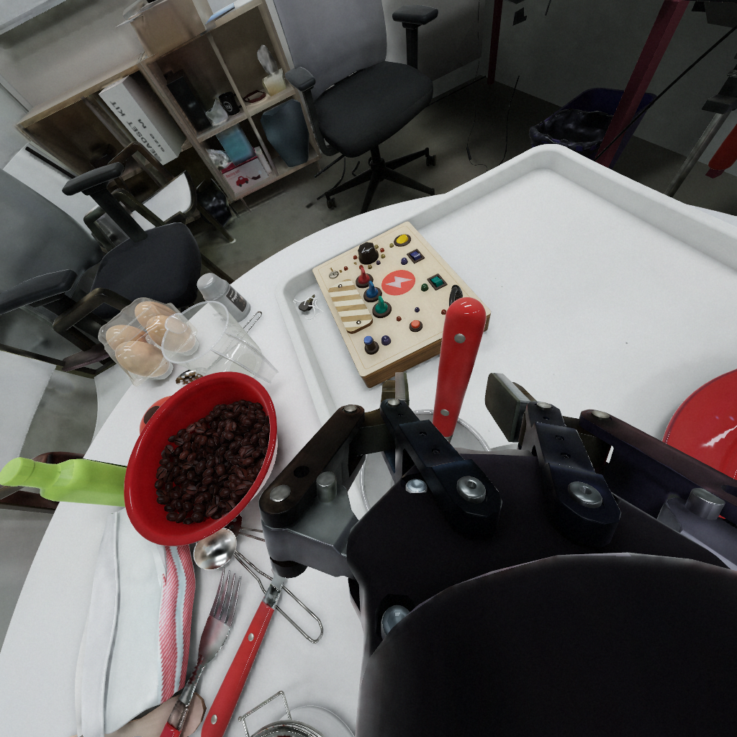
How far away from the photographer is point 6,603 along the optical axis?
724 millimetres

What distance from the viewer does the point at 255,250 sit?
1.826m

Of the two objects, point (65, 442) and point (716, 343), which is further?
point (65, 442)

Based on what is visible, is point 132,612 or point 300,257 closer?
point 132,612

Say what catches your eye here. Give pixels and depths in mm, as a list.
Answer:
- red container (147, 458): 291 mm
- red handled utensil (465, 350): 132 mm
- metal spoon (221, 553): 265 mm
- striped tea towel (154, 579): 242 mm
- green bottle (109, 486): 276 mm

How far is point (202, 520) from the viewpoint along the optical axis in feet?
0.858

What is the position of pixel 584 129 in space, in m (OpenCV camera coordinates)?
(0.804, -0.887, 1.041)

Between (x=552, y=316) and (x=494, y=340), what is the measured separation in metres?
0.066

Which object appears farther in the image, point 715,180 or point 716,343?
point 715,180

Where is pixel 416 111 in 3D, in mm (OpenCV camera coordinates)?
(221, -1187, 1292)

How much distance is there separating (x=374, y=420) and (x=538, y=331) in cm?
25.6

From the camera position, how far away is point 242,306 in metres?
0.415

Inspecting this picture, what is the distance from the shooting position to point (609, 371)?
0.849ft

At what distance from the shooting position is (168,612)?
0.228m

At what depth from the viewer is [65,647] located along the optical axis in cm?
26.6

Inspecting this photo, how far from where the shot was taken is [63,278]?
2.502 feet

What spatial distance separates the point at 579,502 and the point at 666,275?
1.210ft
